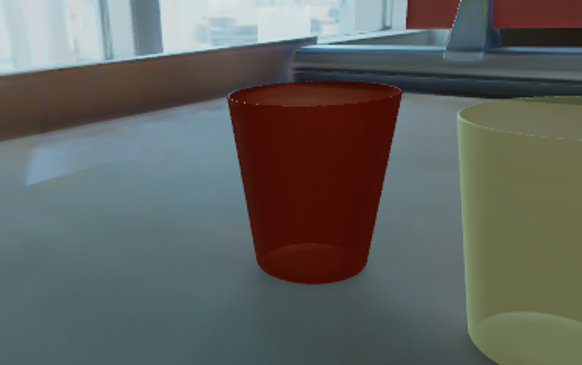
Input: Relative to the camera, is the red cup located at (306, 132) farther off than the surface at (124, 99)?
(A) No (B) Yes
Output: A
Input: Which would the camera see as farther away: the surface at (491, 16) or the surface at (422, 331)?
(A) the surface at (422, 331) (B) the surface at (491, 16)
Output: B
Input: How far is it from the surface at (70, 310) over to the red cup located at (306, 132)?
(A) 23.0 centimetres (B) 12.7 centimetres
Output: B
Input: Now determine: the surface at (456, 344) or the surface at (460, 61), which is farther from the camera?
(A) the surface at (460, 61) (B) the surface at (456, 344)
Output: A
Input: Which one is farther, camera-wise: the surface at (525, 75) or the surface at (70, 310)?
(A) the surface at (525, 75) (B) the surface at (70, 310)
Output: A
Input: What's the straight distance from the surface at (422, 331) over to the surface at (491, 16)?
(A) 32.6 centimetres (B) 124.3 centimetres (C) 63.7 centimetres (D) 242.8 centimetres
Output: C
